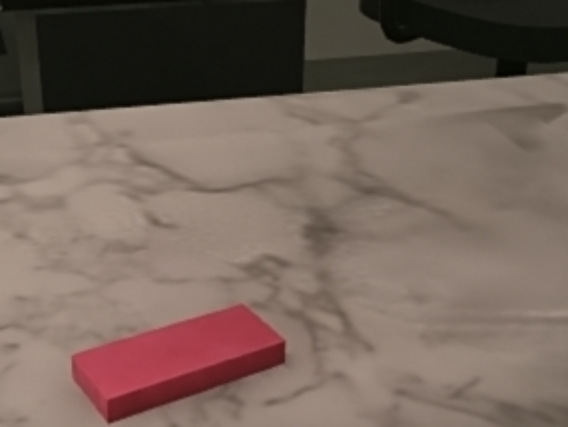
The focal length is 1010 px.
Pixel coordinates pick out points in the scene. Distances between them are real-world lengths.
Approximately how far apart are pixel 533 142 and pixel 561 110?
0.038 meters

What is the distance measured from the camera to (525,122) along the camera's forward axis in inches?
14.55

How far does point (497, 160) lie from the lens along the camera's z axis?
336 mm

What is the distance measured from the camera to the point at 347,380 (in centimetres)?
22.1

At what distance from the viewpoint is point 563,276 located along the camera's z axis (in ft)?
0.873

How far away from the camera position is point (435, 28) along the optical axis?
1.599m

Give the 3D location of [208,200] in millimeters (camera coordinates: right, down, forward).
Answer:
(-23, -4, 302)

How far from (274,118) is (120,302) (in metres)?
0.136

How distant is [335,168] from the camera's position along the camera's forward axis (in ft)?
1.072

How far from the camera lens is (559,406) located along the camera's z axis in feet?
0.704

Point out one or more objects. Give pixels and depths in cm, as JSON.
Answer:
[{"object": "pink block", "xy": [124, 376], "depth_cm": 20.9}]

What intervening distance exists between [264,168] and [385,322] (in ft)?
0.317

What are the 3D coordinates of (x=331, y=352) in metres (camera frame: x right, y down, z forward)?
(0.011, 0.032, 0.231)

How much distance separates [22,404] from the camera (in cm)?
21.0

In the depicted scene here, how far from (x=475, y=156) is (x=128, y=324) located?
0.488 feet
